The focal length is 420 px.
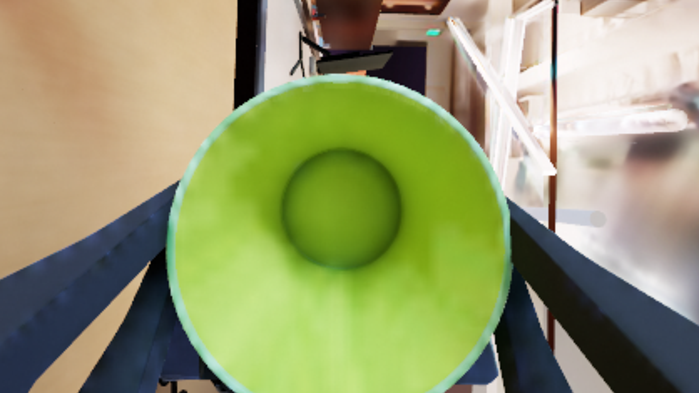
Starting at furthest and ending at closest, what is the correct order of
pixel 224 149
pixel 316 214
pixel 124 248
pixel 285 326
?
pixel 316 214, pixel 285 326, pixel 224 149, pixel 124 248

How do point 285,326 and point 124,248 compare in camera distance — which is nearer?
point 124,248

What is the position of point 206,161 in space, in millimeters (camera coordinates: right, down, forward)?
(-33, -9, 97)

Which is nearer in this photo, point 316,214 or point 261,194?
point 261,194

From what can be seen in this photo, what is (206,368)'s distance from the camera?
0.186 m

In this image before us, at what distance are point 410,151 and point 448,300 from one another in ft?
0.144

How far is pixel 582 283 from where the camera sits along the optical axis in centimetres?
7.2

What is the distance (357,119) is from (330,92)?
2.6 cm

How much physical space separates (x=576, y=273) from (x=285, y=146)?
0.091m

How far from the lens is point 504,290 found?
97mm

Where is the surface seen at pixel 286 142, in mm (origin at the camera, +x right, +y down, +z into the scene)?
(-21, -18, 135)

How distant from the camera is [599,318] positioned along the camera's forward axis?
0.067 m

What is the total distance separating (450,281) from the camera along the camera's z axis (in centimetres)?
12.0

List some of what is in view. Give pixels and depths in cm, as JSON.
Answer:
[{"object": "green plastic cup", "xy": [310, 306], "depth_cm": 14.4}]

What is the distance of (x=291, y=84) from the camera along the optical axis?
9.2cm

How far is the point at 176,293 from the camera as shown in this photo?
9.6 cm

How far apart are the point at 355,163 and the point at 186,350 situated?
9.7 cm

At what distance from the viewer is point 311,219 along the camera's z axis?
0.177m
